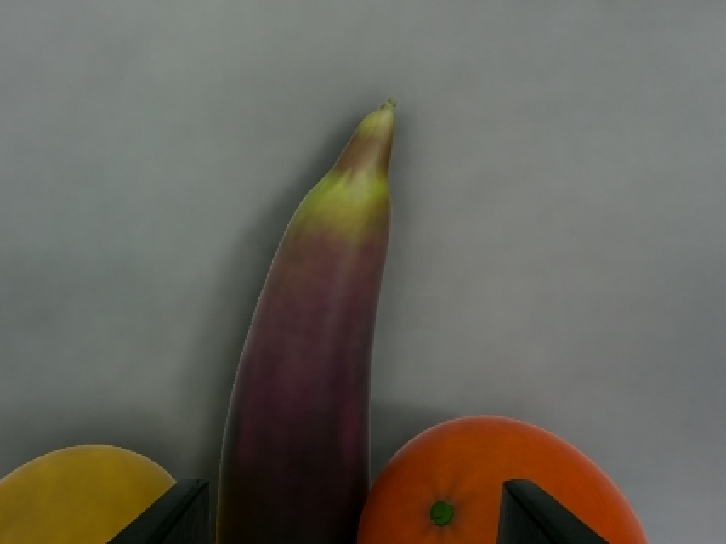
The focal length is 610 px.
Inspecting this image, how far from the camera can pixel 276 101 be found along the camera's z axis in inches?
7.28

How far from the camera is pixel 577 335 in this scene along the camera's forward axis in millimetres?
199

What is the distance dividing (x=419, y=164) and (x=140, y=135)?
0.086m

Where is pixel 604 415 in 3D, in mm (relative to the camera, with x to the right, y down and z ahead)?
(79, 47, 203)

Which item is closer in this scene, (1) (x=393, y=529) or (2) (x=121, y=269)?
(1) (x=393, y=529)

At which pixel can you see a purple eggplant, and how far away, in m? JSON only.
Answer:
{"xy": [311, 334], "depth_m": 0.159}

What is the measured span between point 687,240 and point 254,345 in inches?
5.37

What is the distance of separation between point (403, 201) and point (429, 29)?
0.167 feet

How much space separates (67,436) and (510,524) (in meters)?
0.157

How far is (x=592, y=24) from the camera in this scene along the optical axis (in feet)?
0.600

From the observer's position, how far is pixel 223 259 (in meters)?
0.193

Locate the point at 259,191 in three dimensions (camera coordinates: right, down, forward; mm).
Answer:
(-32, -25, 189)

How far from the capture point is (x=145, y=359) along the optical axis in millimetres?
198

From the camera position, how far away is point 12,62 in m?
0.182

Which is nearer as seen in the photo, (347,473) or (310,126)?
(347,473)

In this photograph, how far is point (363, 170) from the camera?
16.9 cm

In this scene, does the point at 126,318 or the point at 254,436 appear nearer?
the point at 254,436

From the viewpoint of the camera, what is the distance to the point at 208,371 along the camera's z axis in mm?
199
